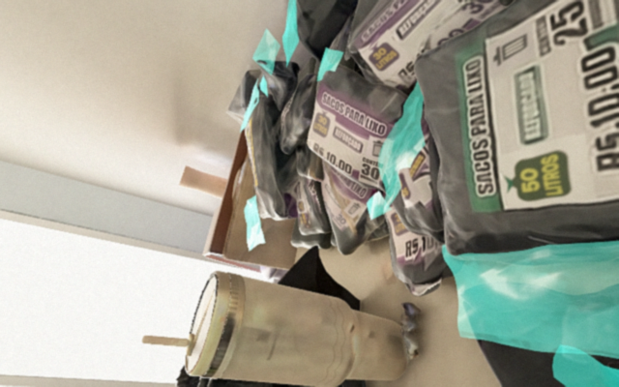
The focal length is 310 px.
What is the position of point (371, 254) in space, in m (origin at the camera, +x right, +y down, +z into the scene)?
(0.104, 0.103, 0.519)

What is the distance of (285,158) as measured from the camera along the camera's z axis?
62.5 cm

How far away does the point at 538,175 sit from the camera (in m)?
0.218

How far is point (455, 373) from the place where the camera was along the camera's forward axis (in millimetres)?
335

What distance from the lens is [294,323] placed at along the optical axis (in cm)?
31.9

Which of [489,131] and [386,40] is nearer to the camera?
[489,131]

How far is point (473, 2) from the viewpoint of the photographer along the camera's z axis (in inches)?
12.36

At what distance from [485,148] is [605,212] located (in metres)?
0.084

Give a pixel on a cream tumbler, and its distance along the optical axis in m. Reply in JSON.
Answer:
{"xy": [276, 327], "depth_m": 0.308}

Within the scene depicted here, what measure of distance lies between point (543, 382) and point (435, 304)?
6.29 inches

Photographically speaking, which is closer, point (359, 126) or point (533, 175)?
point (533, 175)

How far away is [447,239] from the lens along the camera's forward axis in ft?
0.953

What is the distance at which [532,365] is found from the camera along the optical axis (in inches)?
9.22

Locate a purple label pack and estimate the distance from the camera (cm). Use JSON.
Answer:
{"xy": [360, 113], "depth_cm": 38.8}

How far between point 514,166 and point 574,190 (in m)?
0.040

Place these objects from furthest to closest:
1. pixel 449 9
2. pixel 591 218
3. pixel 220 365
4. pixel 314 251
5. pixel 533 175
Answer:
pixel 314 251 → pixel 449 9 → pixel 220 365 → pixel 533 175 → pixel 591 218

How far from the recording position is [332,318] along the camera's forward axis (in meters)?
0.345

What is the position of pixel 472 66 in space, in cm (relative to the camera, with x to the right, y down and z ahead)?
(13.6, -10.6, 26.0)

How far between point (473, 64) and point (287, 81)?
33.8 cm
